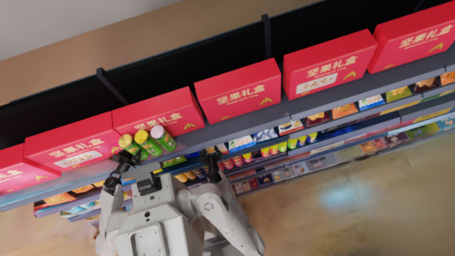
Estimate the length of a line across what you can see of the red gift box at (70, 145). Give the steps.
Real size: about 48.4 cm
Endpoints: (30, 159), (117, 131)
Size in the image = sqrt((117 - 30)^2 + (159 - 131)^2) = 91 px
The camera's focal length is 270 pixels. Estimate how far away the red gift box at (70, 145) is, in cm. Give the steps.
Distance from the camera = focal length * real size / size in the image = 270 * 48.4 / 91 = 143.6 cm
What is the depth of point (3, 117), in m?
1.495
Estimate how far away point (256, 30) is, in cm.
142.1
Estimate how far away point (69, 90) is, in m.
1.450
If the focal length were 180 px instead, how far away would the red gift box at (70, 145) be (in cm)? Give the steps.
Distance from the camera = focal length * real size / size in the image = 180 * 48.4 / 91 = 95.7 cm
